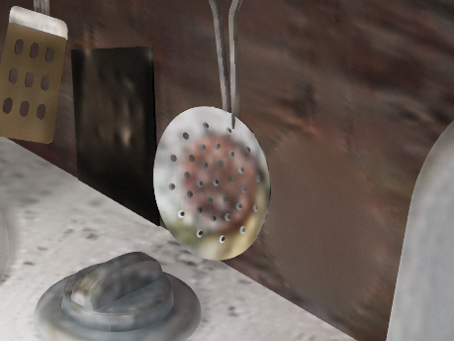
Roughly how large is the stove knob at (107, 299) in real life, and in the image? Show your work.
True span ≈ 3.6 cm
Opposite edges: (64, 314), (168, 279)
Span in pixels = √((168 − 64)² + (314 − 279)²) = 110 px
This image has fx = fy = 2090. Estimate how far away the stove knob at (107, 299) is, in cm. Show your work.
Depth = focal length × true span ÷ span in pixels = 2090 × 3.6 ÷ 110 = 68.4 cm
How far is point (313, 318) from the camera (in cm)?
69.6
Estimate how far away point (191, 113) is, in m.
0.618
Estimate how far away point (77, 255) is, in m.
0.729
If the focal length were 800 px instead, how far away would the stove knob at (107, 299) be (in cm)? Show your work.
Depth = focal length × true span ÷ span in pixels = 800 × 3.6 ÷ 110 = 26.2 cm
